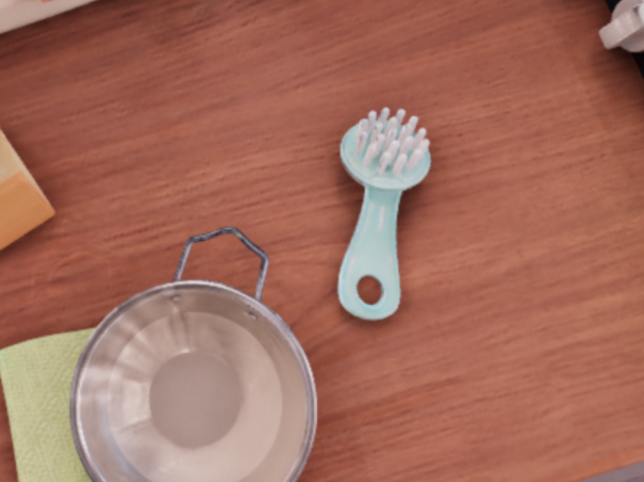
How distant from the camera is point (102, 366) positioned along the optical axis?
0.241 metres

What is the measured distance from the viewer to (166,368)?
260mm

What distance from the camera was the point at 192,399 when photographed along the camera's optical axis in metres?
0.260

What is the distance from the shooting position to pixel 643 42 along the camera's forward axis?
315mm

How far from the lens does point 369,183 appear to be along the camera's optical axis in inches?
11.10

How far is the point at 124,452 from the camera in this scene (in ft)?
0.795

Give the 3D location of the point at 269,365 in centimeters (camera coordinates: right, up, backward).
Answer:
(-2.6, -5.4, -26.2)

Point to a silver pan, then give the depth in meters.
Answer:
(173, 381), 0.260 meters

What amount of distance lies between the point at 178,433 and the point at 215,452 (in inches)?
0.72

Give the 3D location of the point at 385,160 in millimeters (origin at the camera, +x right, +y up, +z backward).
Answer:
(23, 35, -275)

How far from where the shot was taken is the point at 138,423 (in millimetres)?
252

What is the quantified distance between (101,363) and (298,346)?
0.084 metres

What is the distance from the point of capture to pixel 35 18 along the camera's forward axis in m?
0.282

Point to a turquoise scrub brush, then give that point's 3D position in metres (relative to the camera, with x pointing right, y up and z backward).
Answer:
(365, 147), at (0.016, 0.044, -0.291)
